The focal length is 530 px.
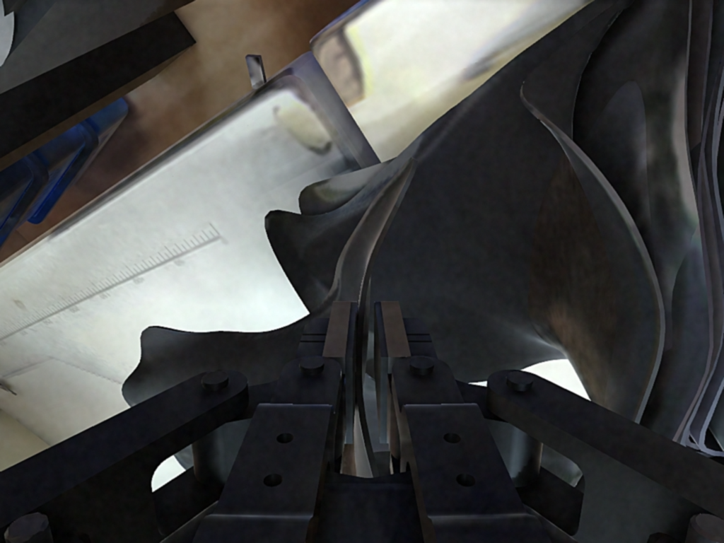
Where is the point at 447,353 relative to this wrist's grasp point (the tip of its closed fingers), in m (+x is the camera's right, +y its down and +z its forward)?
(0.046, 0.025, 0.144)

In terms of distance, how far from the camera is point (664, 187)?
0.15m

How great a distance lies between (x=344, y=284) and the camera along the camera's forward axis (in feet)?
0.64

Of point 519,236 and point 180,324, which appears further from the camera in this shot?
point 180,324

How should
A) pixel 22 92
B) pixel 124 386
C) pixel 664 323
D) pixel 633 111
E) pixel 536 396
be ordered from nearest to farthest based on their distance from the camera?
1. pixel 536 396
2. pixel 664 323
3. pixel 633 111
4. pixel 124 386
5. pixel 22 92

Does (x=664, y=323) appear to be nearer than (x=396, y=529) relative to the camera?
No

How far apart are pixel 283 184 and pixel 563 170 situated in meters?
0.16

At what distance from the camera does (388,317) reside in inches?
5.35

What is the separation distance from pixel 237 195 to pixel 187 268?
8.7 centimetres

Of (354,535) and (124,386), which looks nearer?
(354,535)

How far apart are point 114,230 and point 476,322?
0.27 m

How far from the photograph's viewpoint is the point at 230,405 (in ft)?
0.32

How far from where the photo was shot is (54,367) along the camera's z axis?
540 millimetres

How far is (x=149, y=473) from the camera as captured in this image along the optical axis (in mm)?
85

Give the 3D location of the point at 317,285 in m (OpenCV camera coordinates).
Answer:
(-0.023, 0.007, 0.266)

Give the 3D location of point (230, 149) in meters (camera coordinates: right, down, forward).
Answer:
(-0.074, -0.069, 0.299)

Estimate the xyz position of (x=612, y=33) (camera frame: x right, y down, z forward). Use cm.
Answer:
(9.5, -9.0, 20.0)

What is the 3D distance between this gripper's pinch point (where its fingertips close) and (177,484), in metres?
0.06

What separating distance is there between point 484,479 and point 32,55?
0.39 meters

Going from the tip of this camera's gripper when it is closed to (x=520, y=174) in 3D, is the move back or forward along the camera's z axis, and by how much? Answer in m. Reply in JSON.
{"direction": "forward", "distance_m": 0.063}

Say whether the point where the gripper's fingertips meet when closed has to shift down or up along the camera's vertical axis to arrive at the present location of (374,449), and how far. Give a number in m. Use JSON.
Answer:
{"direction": "down", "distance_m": 0.111}

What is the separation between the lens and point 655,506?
0.251ft

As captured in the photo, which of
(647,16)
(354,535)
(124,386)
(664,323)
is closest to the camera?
(354,535)

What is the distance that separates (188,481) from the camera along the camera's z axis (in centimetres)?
10.4

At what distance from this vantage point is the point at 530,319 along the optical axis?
21.5cm

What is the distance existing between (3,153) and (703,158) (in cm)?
77.4

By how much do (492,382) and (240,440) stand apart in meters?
0.05
